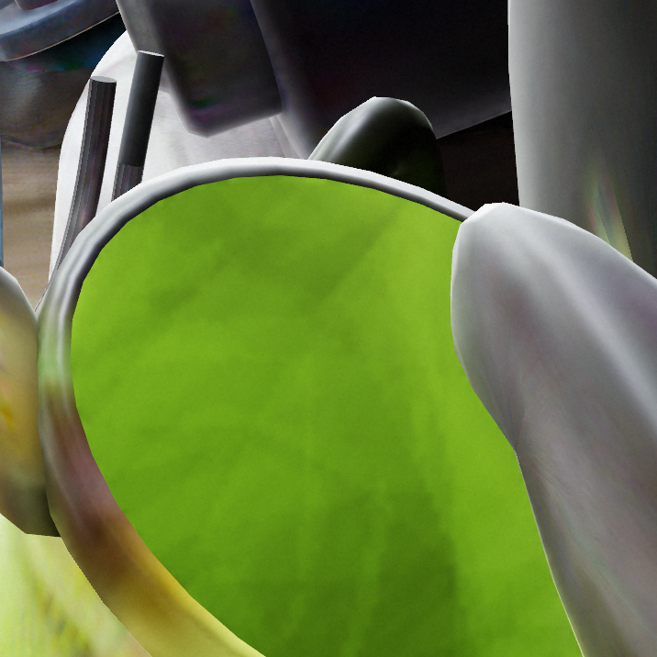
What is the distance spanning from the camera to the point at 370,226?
1.422 ft

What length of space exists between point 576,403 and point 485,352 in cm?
3.2

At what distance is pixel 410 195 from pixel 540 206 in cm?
8.2

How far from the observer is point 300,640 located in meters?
0.479

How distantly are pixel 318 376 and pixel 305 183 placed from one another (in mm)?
40

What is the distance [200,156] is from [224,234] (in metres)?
0.562

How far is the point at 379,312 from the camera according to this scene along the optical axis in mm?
443

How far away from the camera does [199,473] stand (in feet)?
1.510

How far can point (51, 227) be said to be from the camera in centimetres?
124.9

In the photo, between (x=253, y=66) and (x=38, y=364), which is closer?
(x=38, y=364)

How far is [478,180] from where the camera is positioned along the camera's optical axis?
0.925 meters

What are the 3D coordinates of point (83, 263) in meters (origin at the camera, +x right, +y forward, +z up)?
(-0.035, 0.389, 0.009)

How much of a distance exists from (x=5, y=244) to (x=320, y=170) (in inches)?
32.43

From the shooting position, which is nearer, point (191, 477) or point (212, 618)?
point (212, 618)

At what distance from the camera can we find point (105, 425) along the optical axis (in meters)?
0.439

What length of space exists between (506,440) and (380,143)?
0.053m

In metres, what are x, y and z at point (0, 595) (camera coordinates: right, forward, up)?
(-0.047, 0.397, -0.039)

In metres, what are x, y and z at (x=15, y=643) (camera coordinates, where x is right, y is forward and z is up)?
(-0.045, 0.393, -0.045)

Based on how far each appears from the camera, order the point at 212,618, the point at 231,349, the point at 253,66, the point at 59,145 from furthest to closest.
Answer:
the point at 59,145, the point at 253,66, the point at 231,349, the point at 212,618

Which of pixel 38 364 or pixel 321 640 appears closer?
pixel 38 364

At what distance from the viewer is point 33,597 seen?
38.5 cm

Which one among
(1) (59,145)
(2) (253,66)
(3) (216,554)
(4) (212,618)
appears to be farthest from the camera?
(1) (59,145)

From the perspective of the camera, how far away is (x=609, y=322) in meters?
0.347
